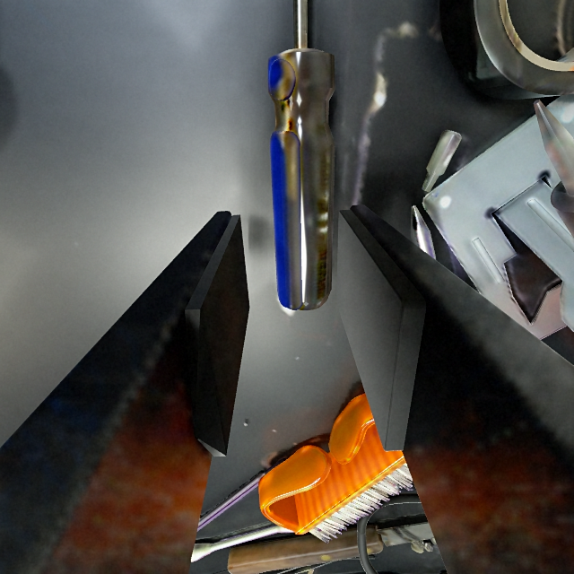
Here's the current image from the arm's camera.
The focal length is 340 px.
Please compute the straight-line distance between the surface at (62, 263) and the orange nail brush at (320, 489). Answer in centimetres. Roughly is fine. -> 14
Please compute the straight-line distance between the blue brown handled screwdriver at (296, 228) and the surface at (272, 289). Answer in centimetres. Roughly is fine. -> 4
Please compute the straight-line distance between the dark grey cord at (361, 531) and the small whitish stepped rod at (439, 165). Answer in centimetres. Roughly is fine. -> 16
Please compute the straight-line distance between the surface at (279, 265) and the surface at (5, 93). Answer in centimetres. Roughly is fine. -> 9
